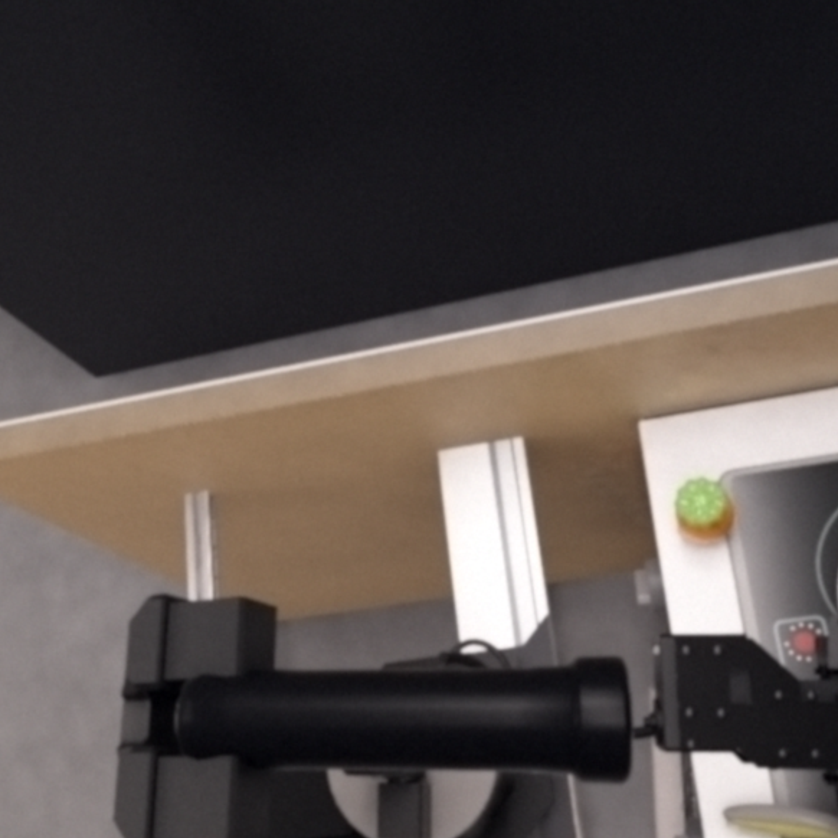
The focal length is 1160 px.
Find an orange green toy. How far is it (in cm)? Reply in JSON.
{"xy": [706, 513], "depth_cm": 78.2}
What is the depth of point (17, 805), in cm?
148.3
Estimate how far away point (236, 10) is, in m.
0.97
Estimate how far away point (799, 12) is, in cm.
103.7
